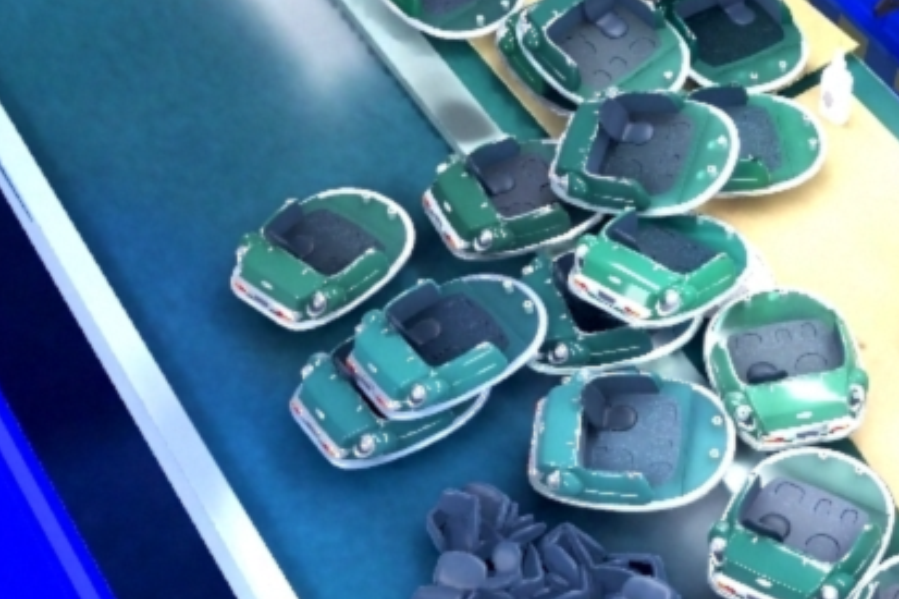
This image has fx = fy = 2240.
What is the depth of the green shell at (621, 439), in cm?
210.8
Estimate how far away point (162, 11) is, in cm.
262.5
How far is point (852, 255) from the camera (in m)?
2.298
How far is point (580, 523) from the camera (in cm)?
211.6
